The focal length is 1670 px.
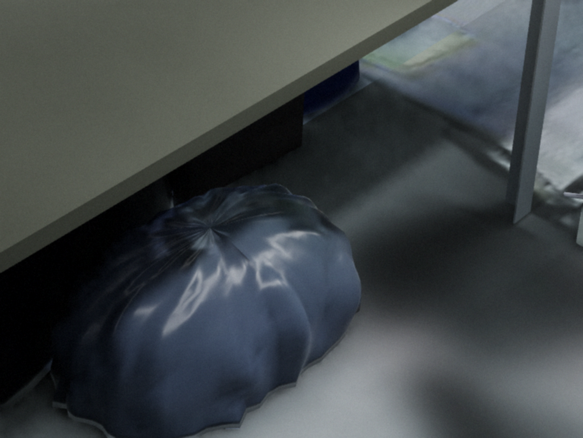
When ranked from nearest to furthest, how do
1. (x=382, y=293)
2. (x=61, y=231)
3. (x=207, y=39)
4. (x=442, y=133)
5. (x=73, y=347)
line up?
1. (x=61, y=231)
2. (x=207, y=39)
3. (x=73, y=347)
4. (x=382, y=293)
5. (x=442, y=133)

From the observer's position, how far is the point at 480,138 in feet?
7.466

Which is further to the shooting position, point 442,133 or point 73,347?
point 442,133

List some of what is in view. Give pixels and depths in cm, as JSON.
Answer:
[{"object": "dark bag", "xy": [219, 337], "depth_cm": 173.7}]

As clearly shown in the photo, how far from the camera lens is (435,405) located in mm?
1823

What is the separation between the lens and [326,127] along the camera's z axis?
2283 mm

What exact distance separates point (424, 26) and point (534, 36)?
1.746 ft

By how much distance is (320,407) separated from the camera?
5.951 ft

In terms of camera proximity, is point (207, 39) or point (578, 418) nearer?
point (207, 39)

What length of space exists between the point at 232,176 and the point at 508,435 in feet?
1.834

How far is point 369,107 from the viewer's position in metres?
2.330

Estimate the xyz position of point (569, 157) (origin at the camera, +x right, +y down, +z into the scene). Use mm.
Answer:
(374, -82, 2243)

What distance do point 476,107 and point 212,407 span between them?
0.762 m

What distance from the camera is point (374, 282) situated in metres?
2.001

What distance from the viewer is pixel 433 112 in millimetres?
2325

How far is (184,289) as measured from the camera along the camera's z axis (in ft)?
5.699

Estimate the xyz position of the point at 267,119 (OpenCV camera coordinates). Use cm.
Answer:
(-3.1, -12.9, 215.9)

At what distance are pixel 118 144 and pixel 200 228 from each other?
348mm
